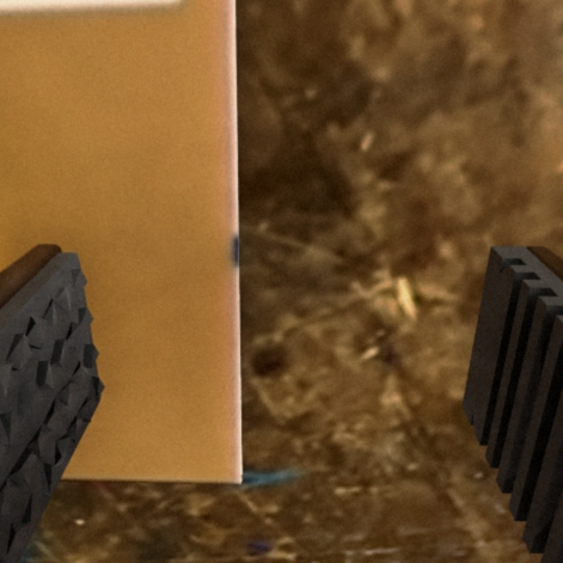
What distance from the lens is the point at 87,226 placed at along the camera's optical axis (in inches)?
3.75

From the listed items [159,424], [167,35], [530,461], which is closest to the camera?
[530,461]

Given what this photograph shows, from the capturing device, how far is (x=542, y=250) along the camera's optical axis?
66 mm

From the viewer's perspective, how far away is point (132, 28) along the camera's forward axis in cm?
8.2

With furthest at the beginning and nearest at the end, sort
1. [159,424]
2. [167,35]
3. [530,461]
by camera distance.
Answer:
[159,424], [167,35], [530,461]

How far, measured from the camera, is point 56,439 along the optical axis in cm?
6.2

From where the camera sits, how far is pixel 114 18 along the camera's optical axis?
0.268ft

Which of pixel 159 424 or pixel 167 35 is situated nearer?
pixel 167 35

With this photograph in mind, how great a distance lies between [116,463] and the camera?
0.386ft

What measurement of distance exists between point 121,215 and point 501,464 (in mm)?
69

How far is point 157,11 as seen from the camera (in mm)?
81

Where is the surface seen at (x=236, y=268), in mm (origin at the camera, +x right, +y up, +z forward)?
(-8, 2, 98)

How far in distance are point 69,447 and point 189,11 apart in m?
0.063

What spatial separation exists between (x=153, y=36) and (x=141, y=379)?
6.2cm

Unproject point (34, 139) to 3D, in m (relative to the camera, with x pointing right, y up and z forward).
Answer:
(-0.040, 0.023, 0.089)

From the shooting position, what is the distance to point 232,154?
3.54 inches

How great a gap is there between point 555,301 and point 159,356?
74mm

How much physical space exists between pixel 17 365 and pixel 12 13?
58 mm

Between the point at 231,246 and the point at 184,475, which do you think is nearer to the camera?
the point at 231,246

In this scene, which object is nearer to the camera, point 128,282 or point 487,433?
point 487,433

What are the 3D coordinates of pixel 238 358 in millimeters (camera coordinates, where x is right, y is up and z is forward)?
(-8, -15, 106)

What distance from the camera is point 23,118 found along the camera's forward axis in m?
0.088

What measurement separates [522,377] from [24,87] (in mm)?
82
